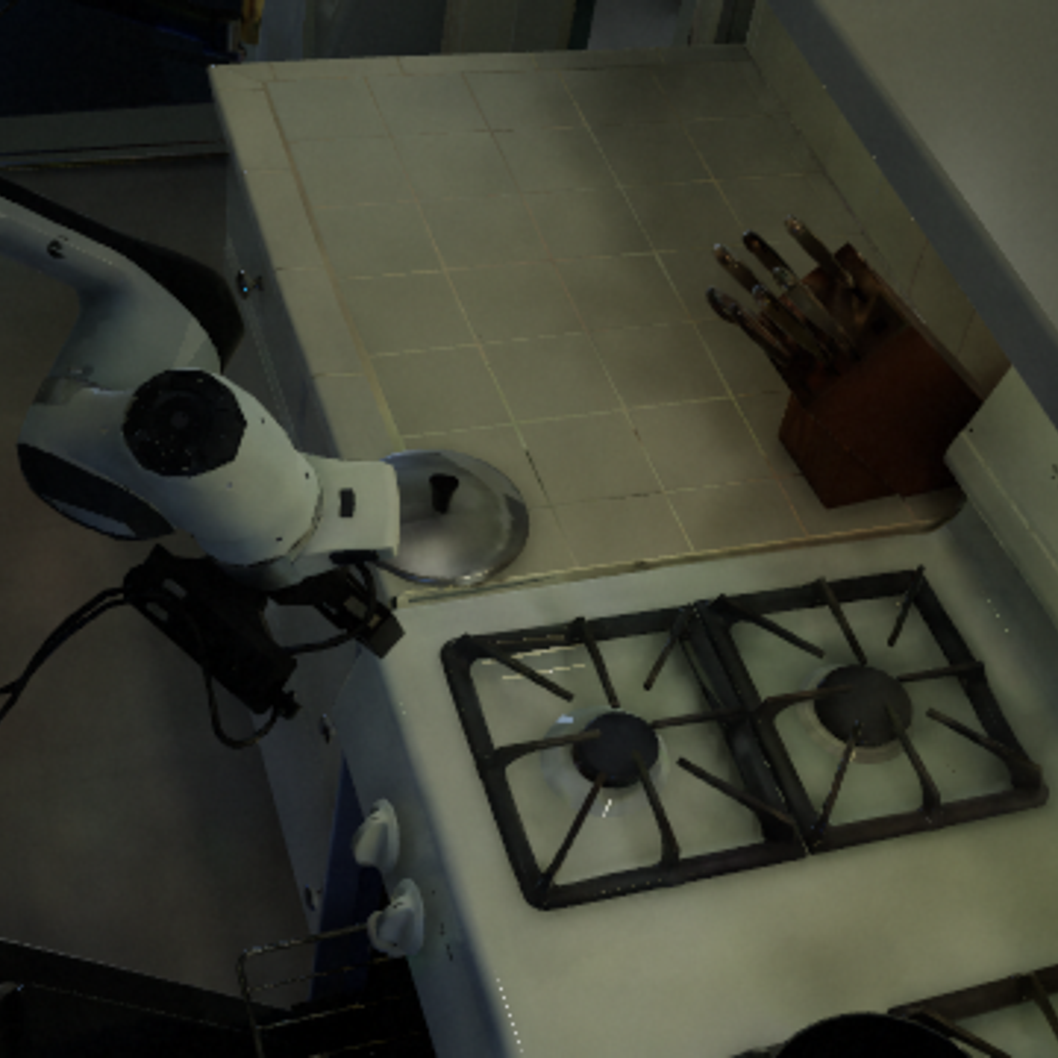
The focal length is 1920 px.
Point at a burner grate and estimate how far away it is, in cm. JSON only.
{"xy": [677, 868], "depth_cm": 146.1}
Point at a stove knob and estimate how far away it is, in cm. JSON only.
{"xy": [395, 918], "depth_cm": 145.7}
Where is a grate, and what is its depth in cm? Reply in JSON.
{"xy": [933, 818], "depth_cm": 154.9}
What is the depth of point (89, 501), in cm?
117.8
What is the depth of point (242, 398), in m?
1.146
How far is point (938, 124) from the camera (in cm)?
105.0
